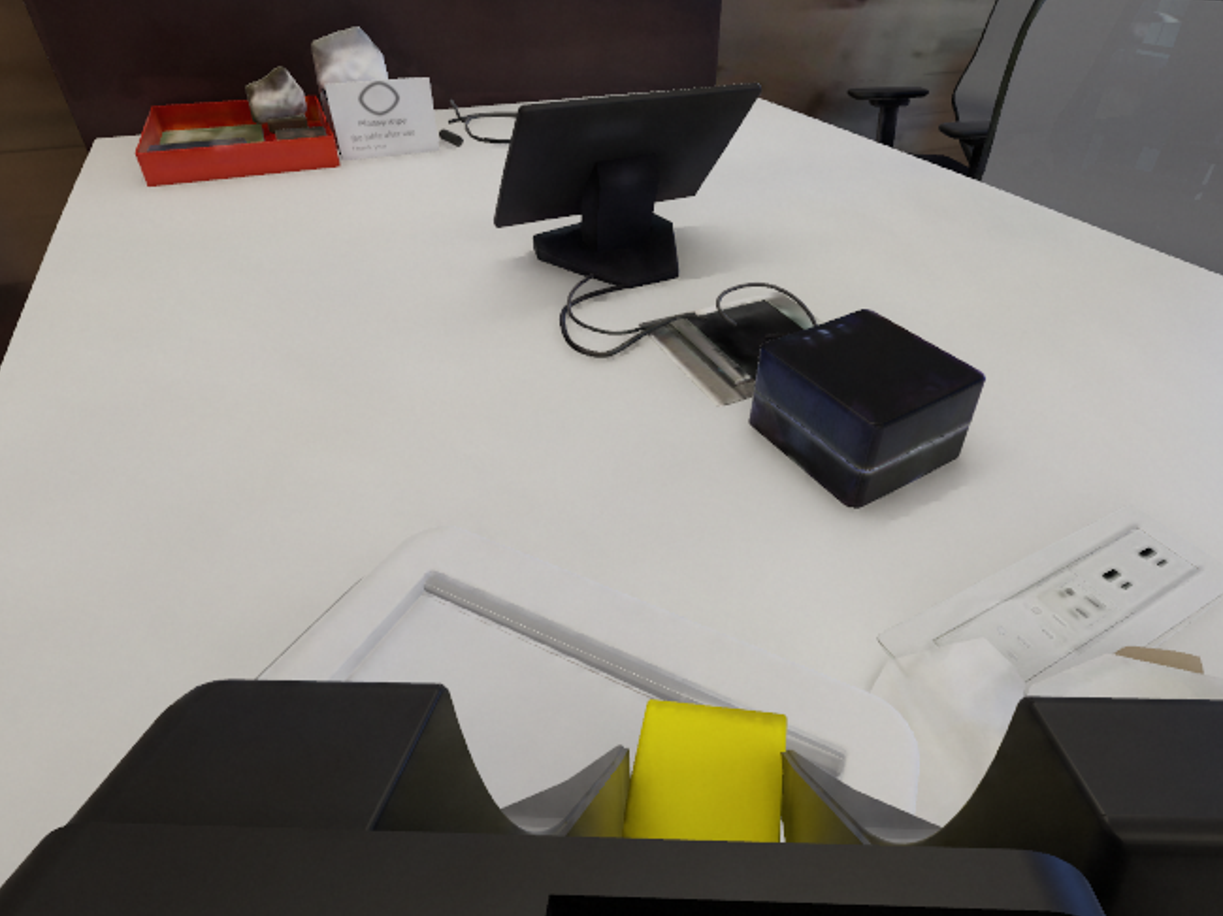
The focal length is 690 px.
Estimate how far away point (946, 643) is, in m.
0.382
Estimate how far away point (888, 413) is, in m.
0.442
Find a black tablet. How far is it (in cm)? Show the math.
Pixel: (549, 176)
Edge pixels: (596, 278), (641, 92)
Size in the image = sqrt((641 - 596)^2 + (278 - 92)^2) = 191 px
Real size: about 19.5 cm
Distance = focal length * real size / size in the image = 690 * 19.5 / 191 = 70.4 cm
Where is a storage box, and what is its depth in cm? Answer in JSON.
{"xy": [683, 694], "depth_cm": 22.6}
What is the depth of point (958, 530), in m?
0.454
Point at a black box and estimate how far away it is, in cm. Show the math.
Pixel: (822, 389)
Edge pixels: (759, 352), (951, 459)
Size in the image = sqrt((951 - 759)^2 + (459 - 352)^2) = 220 px
Real size: about 15.9 cm
Distance = focal length * real size / size in the image = 690 * 15.9 / 220 = 49.9 cm
